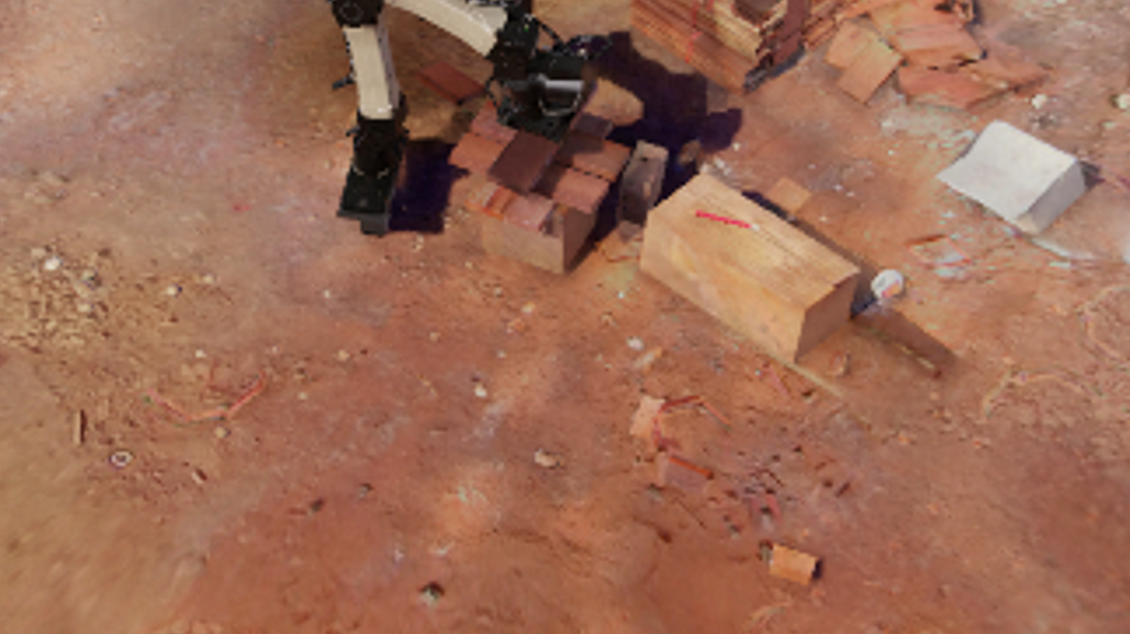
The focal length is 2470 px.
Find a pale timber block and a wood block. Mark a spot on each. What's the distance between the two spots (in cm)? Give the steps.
Pale timber block: at (799, 306), depth ≈ 377.6 cm
Wood block: at (648, 166), depth ≈ 404.7 cm
Gap in the image plane ≈ 29.3 cm
Depth gap = 404.7 - 377.6 = 27.1 cm
Straight-line distance = sqrt(gap in the image plane^2 + depth gap^2) = sqrt(29.3^2 + 27.1^2) = 39.9 cm
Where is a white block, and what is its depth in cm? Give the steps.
Position in the image: (1044, 173)
Opposite edges: (965, 144), (1069, 206)
Span in pixels = sqrt((1069 - 965)^2 + (206 - 144)^2) = 121 px
Real span ≈ 19.6 cm
Distance = focal length * real span / span in pixels = 2470 * 19.6 / 121 = 400.1 cm
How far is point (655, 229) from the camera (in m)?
3.934
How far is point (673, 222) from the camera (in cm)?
391.2
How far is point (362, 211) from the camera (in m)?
3.951
